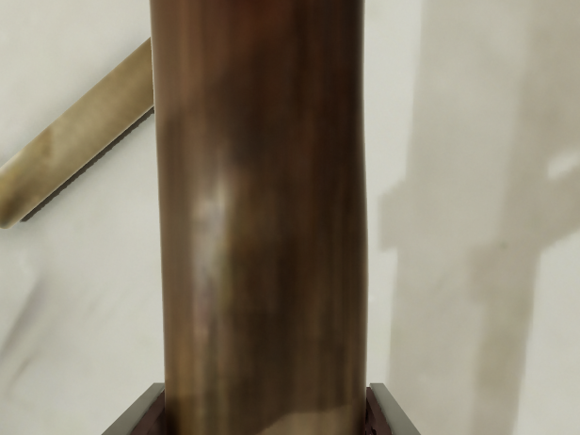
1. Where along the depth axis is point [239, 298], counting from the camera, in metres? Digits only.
0.145
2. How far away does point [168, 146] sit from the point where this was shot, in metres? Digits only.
0.141
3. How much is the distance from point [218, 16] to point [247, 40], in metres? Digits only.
0.007
